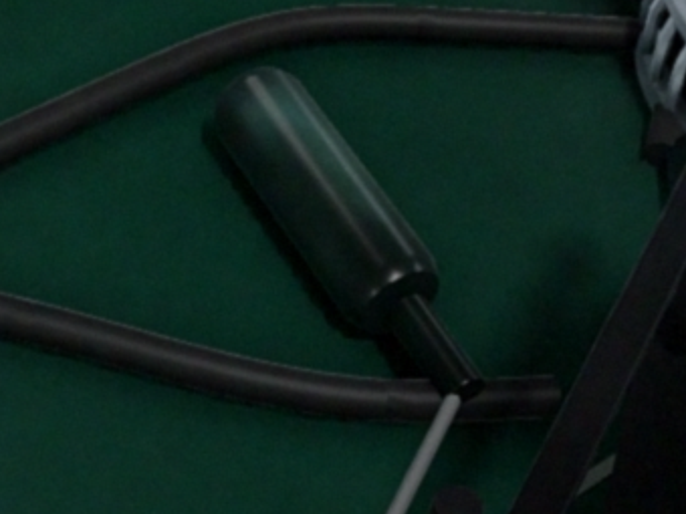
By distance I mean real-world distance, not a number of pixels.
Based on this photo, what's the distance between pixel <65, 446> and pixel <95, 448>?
6mm
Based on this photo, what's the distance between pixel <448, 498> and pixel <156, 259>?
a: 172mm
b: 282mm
a: 172mm
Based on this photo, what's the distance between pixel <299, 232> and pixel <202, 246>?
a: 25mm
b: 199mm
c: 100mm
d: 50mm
a: 25mm
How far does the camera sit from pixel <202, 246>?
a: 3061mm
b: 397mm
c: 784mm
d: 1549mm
b: 397mm
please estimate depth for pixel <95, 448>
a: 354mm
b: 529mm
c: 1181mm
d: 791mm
a: 354mm
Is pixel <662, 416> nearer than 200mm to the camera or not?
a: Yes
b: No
b: No
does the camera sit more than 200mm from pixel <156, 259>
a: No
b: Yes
b: Yes
